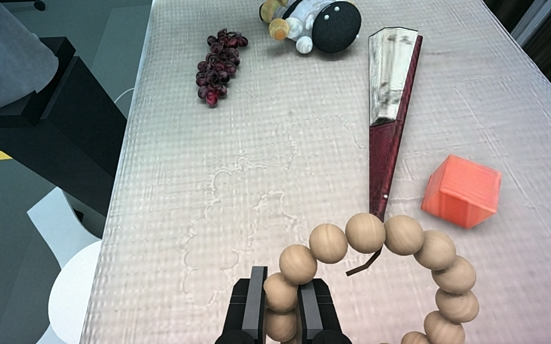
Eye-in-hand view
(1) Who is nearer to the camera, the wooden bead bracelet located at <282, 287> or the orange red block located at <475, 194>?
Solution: wooden bead bracelet
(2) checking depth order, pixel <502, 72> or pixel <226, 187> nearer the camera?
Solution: pixel <226, 187>
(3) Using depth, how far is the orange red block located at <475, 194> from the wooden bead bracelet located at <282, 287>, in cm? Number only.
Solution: 25.7
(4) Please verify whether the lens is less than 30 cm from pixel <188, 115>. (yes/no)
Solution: No.
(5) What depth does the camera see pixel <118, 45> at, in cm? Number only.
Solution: 156.5
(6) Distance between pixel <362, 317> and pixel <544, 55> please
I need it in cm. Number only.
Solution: 82.2
